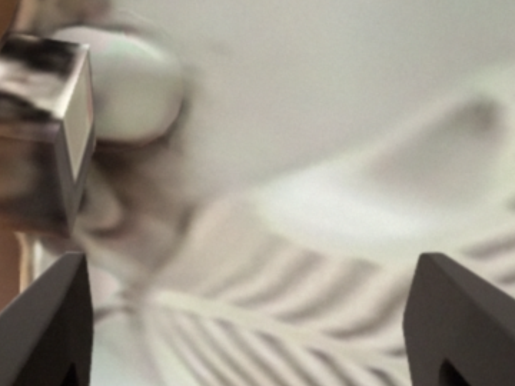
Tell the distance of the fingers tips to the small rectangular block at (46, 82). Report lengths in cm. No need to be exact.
roughly 7 centimetres
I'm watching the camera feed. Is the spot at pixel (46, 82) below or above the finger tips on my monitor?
above
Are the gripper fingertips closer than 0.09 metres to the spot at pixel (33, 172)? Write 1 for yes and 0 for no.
1
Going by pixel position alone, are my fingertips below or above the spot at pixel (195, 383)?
above
